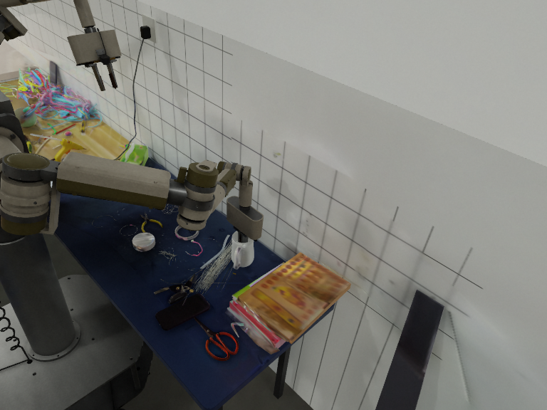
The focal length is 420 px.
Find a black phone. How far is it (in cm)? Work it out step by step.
Location: (184, 312)
Endpoints: (158, 323), (206, 299)
Apparent size = √((206 - 158)² + (323 - 299)²) = 54 px
Actual size ≈ 16.1 cm
Distance = focal length × actual size / apparent size = 420 × 16.1 / 54 = 125.2 cm
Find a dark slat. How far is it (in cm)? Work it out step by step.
Location: (406, 396)
Endpoints: (396, 349), (429, 360)
Apparent size = √((429 - 396)² + (360 - 349)²) = 35 px
Actual size ≈ 9.6 cm
Distance = focal length × actual size / apparent size = 420 × 9.6 / 35 = 115.2 cm
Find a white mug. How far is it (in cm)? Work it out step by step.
Location: (242, 255)
Endpoints: (231, 250), (254, 250)
Apparent size = 254 - 231 = 23 px
Actual size ≈ 7.9 cm
Distance = focal length × actual size / apparent size = 420 × 7.9 / 23 = 144.3 cm
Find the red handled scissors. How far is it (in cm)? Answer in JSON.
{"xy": [210, 334], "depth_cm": 126.1}
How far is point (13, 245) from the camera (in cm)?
122.6
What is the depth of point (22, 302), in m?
1.366
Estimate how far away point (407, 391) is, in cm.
125.1
